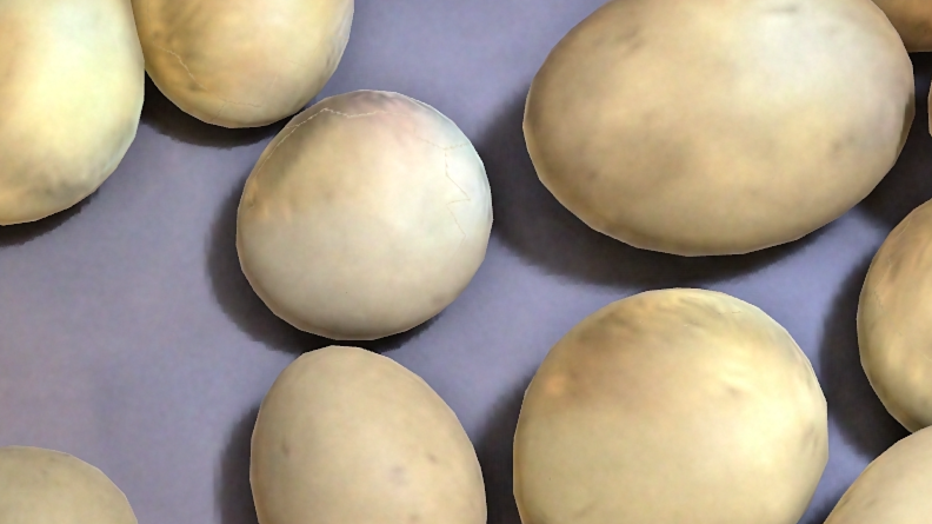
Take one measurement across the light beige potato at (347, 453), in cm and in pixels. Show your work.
Physical size ≈ 2.9 cm
Edges: (250, 453), (475, 453)
Apparent size = 475 − 250 = 225 px
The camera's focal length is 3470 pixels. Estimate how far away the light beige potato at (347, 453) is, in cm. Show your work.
Distance from the camera = focal length × physical size ÷ apparent size = 3470 × 2.9 ÷ 225 = 44.7 cm
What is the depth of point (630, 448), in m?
0.424
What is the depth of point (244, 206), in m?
0.455
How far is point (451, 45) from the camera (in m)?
0.481
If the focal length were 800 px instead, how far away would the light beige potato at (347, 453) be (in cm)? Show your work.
Distance from the camera = focal length × physical size ÷ apparent size = 800 × 2.9 ÷ 225 = 10.3 cm
